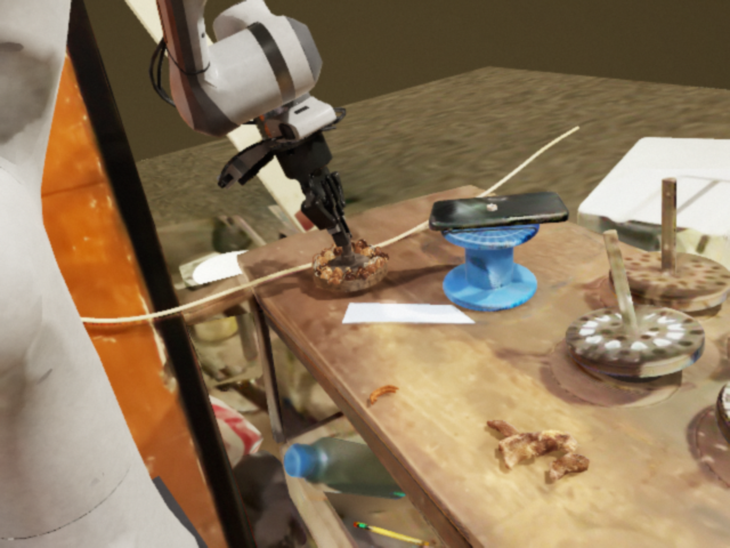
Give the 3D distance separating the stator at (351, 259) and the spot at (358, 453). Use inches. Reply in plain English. roughly 13.4 inches
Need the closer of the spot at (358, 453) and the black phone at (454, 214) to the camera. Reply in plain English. The black phone at (454, 214) is closer.
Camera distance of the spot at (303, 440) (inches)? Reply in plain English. Its depth is about 43.3 inches.
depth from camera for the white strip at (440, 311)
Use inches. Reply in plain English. Close to 32.5 inches.
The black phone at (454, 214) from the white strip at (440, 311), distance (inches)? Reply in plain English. About 5.4 inches apart.
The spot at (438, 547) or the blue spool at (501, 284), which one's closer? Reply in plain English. The blue spool at (501, 284) is nearer the lens.
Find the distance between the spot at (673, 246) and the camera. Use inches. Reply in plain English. It's roughly 30.0 inches from the lens.
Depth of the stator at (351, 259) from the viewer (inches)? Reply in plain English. Looks like 35.9 inches.
